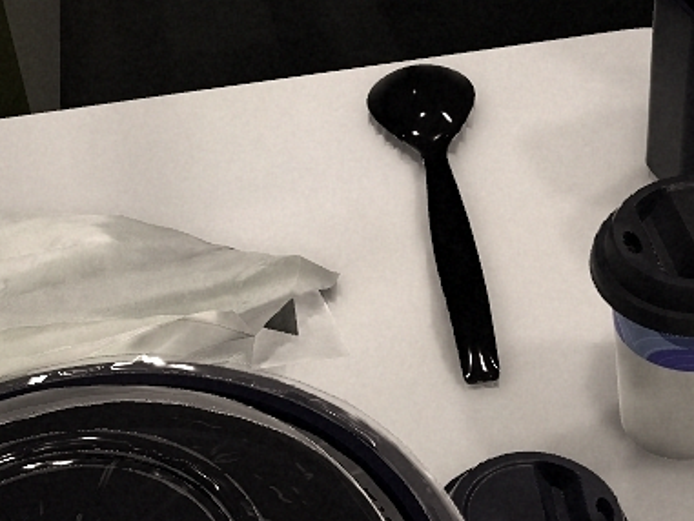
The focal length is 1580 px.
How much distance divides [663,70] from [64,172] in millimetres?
314

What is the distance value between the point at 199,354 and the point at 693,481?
213 millimetres

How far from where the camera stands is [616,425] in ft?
2.20

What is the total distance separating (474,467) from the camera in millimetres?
631

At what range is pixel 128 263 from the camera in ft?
2.47

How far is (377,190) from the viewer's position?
2.624 ft

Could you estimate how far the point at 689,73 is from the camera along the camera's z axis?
717mm

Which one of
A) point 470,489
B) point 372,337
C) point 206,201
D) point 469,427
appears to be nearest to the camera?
point 470,489

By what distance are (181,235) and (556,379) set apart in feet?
0.64

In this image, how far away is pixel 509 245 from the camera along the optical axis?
2.498ft

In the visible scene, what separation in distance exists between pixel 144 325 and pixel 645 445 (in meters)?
0.22

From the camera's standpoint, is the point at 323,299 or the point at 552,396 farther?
the point at 323,299

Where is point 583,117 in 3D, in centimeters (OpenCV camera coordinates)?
(12.6, -7.6, 83.3)

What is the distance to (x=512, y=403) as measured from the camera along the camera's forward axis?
0.69 meters

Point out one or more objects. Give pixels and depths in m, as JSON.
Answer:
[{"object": "black spoon", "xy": [405, 99], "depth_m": 0.829}]

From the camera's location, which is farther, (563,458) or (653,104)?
(653,104)

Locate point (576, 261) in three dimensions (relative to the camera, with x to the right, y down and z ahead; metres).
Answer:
(0.109, 0.000, 0.749)

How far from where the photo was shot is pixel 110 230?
766 mm
